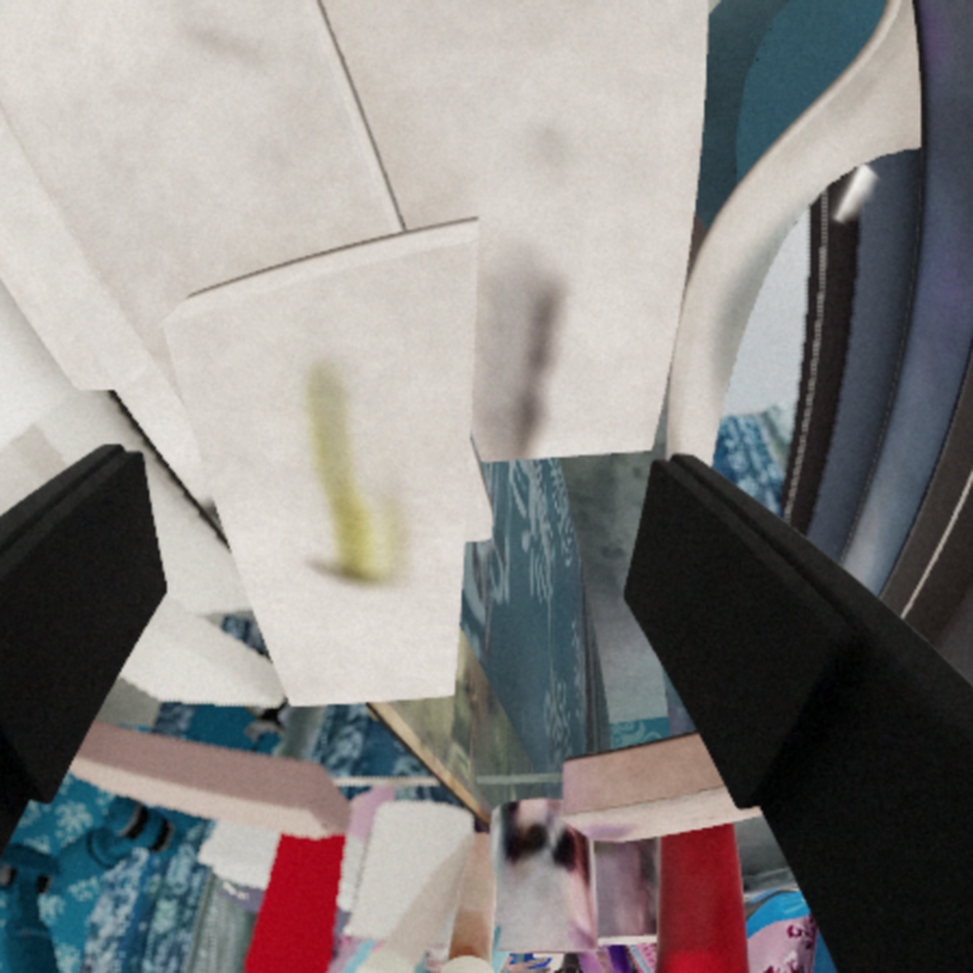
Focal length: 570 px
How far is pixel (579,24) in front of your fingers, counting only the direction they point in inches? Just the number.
0.3
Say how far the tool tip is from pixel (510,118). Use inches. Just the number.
2.4
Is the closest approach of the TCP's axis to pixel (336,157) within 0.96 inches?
nope
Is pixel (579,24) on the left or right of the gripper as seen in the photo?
right
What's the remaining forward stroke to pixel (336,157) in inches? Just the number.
0.3
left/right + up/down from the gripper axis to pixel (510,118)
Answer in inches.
right 0.6; up 2.2
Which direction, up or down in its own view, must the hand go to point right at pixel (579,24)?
up
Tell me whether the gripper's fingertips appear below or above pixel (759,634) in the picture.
above
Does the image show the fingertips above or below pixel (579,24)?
below
